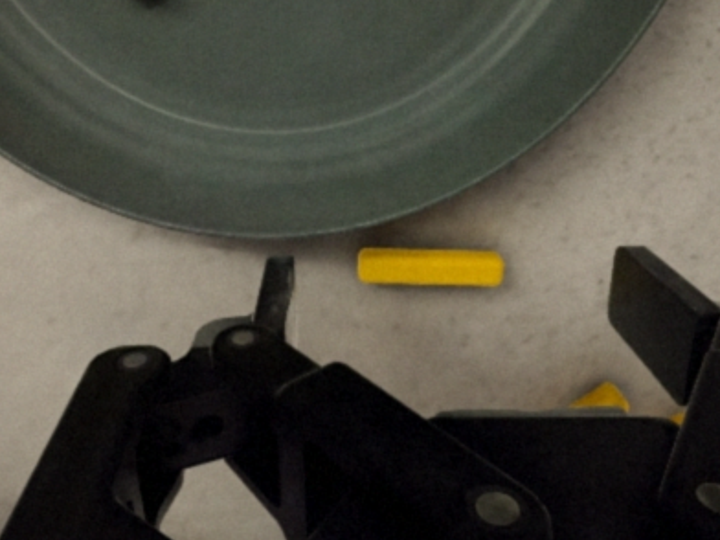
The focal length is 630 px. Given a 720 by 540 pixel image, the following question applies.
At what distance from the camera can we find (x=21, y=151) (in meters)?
0.183

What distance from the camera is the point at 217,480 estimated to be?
279 millimetres

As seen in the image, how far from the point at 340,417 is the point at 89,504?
0.033 metres

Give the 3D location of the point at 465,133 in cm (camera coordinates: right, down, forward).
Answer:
(3.4, -4.5, 20.3)

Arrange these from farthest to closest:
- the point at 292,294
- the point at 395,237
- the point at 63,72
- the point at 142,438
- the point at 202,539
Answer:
the point at 202,539
the point at 395,237
the point at 63,72
the point at 292,294
the point at 142,438

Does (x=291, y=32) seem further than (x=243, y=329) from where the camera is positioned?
Yes

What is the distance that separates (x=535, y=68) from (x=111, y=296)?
17.3 centimetres

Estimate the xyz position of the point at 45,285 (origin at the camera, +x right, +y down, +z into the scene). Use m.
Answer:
(-0.120, 0.005, 0.238)

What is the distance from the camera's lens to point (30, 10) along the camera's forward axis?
193 millimetres

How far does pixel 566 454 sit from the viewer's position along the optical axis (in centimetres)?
9.2

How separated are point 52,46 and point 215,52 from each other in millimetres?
53

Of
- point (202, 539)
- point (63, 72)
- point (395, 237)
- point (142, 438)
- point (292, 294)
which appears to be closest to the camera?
point (142, 438)

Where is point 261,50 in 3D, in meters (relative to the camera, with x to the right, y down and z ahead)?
(-0.033, -0.073, 0.202)

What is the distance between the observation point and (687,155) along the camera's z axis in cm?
22.8

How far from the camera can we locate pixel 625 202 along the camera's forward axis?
235mm

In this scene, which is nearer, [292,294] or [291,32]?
[292,294]

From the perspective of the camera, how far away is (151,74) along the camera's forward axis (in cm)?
20.4

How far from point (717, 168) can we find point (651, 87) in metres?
0.041

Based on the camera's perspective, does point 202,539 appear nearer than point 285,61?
No

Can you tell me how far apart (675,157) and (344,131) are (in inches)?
4.70

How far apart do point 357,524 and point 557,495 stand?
1.03 inches

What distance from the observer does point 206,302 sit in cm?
24.4

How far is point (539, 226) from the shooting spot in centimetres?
23.7
